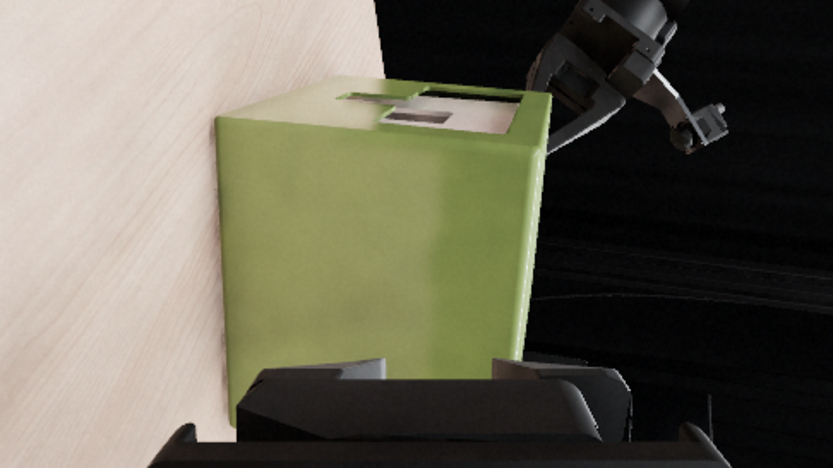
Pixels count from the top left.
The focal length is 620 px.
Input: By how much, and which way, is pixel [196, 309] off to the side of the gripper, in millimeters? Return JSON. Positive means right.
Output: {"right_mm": -95}
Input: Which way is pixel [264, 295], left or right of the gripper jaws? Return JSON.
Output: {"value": "left"}
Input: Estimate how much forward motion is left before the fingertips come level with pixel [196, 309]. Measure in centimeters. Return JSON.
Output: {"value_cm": 3.8}
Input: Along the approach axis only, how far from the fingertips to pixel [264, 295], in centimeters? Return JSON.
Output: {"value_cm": 4.8}
